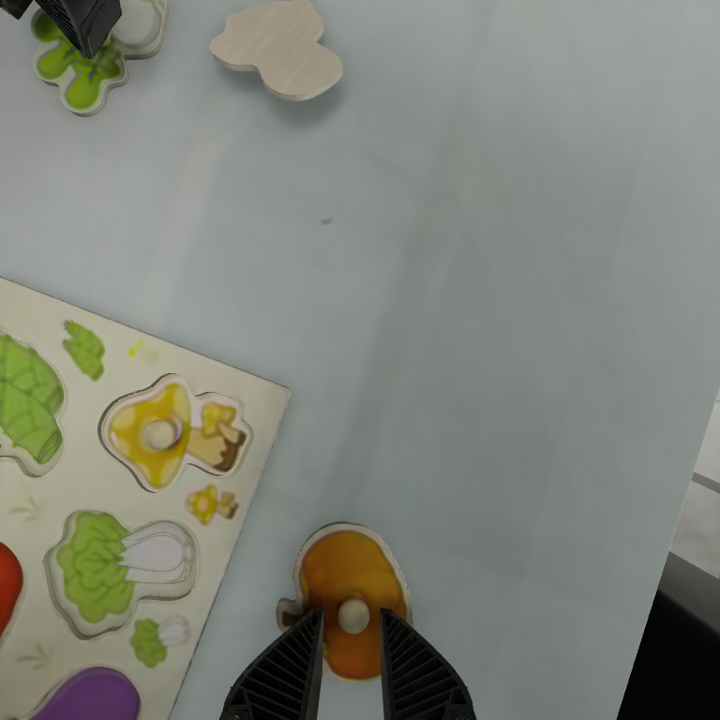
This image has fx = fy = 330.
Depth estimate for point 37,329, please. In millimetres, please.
151 millimetres
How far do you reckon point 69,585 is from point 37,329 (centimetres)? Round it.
12 centimetres
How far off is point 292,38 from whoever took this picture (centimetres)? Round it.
15 centimetres
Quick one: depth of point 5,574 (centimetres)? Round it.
15 centimetres
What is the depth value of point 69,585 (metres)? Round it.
0.15 metres
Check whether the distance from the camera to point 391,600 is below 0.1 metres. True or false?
false
